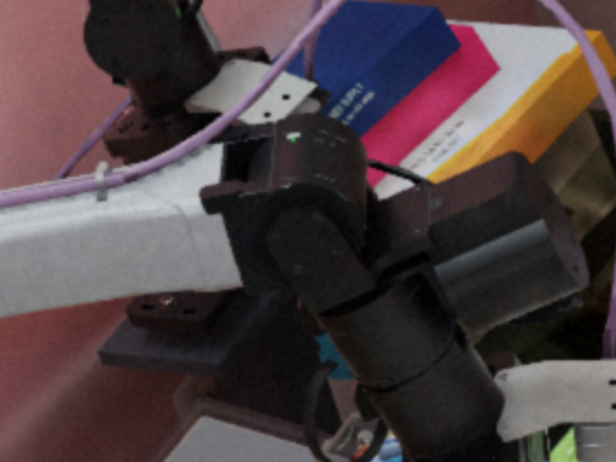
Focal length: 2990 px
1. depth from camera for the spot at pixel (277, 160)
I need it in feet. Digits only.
4.6
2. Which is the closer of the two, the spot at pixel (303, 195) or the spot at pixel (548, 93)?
spot at pixel (303, 195)
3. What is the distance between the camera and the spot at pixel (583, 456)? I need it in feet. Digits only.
4.8
